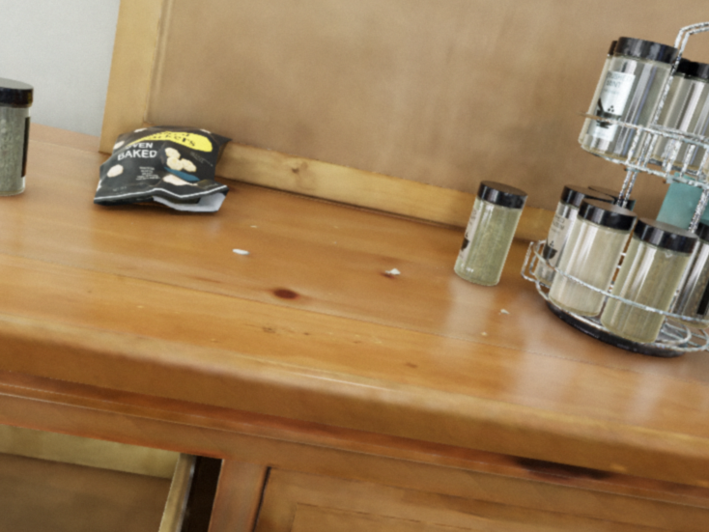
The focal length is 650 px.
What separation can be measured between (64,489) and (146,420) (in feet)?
0.666

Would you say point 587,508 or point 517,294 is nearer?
point 587,508

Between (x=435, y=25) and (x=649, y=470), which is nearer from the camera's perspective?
(x=649, y=470)

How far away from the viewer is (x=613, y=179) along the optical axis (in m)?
0.786

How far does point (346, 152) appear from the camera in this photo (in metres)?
0.748

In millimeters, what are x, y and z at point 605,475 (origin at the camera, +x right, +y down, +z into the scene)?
(181, 151, 483)

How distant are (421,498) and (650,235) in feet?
0.859

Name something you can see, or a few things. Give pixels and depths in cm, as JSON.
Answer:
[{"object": "black snack bag", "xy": [135, 179], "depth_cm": 58.8}, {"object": "spice bottle", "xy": [490, 249], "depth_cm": 60.0}]

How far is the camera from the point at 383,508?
0.492 meters

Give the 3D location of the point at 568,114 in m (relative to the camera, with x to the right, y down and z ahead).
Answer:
(0.248, -0.176, 0.759)

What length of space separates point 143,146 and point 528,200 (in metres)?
0.445

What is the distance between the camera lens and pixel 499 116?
2.469 feet

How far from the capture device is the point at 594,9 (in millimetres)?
729

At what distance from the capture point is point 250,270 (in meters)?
0.512

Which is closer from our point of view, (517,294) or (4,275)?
(4,275)

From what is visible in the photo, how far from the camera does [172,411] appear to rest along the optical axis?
437mm

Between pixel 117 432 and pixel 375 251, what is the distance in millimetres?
288

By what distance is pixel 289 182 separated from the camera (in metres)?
0.749
